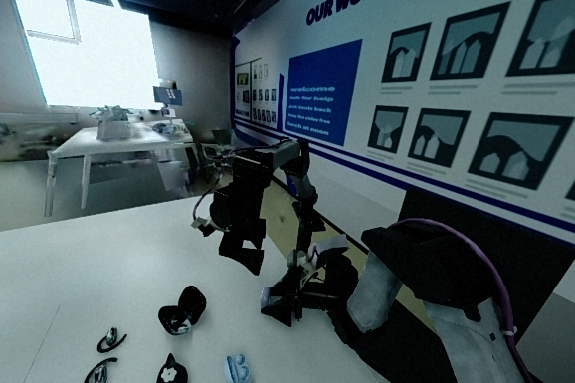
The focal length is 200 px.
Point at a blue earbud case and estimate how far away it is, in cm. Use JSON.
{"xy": [232, 373], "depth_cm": 35.6}
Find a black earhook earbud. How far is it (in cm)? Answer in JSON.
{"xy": [101, 373], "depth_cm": 35.7}
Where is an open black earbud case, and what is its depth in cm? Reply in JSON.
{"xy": [171, 322], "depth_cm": 41.8}
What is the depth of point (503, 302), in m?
0.210
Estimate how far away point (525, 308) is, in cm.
57.2
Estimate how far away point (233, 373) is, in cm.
35.6
